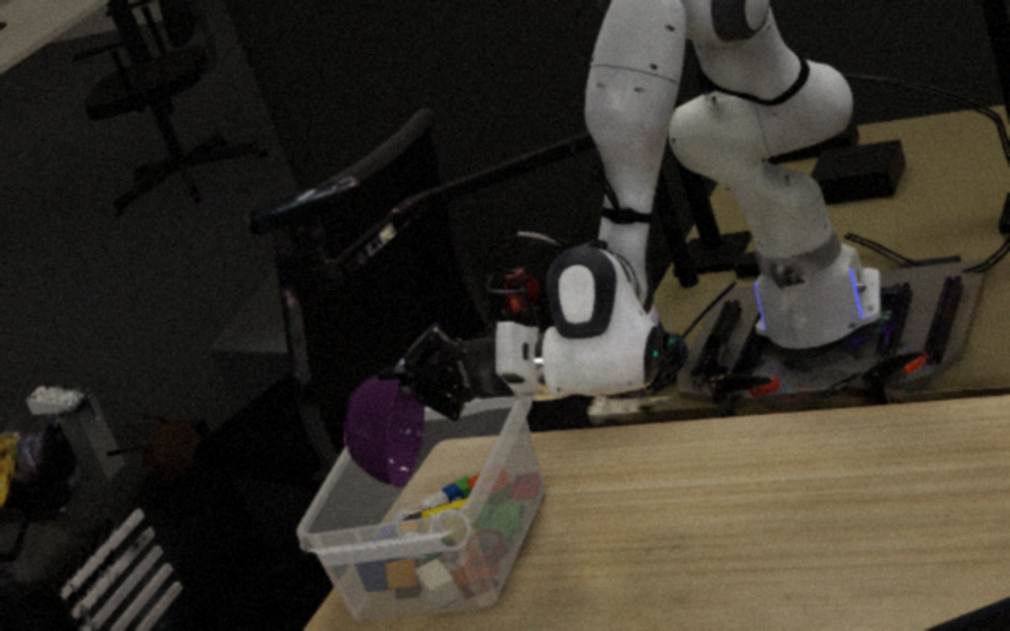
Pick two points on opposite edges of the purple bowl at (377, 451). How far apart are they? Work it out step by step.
Actual span ≈ 12.7 cm
Edge pixels: (373, 477), (393, 380)
Apparent span = √((393 − 373)² + (477 − 380)²) = 99 px
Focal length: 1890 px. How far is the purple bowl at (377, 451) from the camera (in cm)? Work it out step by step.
Depth = focal length × actual span / apparent span = 1890 × 12.7 / 99 = 242.5 cm
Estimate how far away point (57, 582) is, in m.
3.865
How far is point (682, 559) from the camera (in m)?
2.297
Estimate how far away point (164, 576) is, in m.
4.130
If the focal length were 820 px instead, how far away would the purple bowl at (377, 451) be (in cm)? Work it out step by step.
Depth = focal length × actual span / apparent span = 820 × 12.7 / 99 = 105.2 cm
